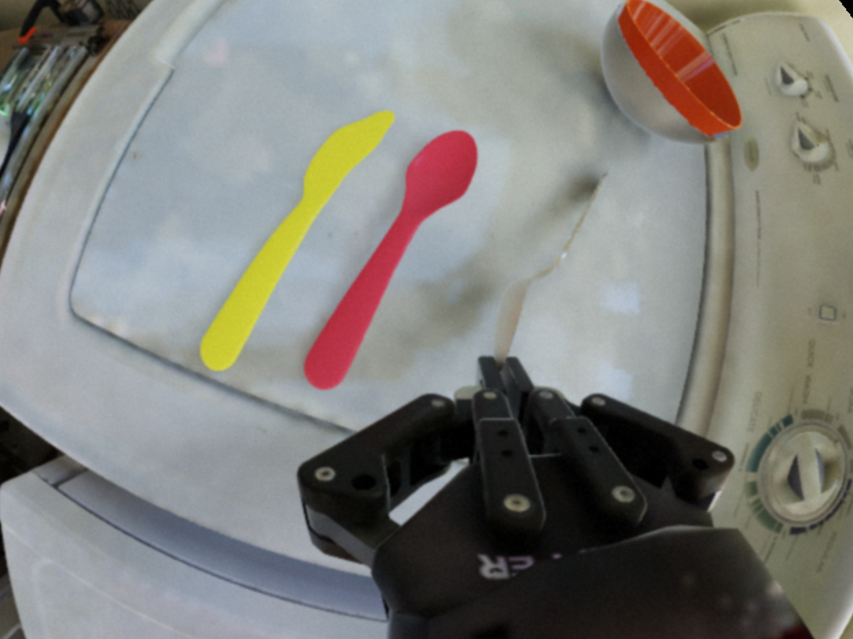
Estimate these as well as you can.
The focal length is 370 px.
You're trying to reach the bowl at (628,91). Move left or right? right
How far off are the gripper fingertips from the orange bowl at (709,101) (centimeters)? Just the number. 28.9
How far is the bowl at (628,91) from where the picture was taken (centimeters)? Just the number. 17.8
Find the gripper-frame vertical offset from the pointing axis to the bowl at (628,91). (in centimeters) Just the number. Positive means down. -16.5
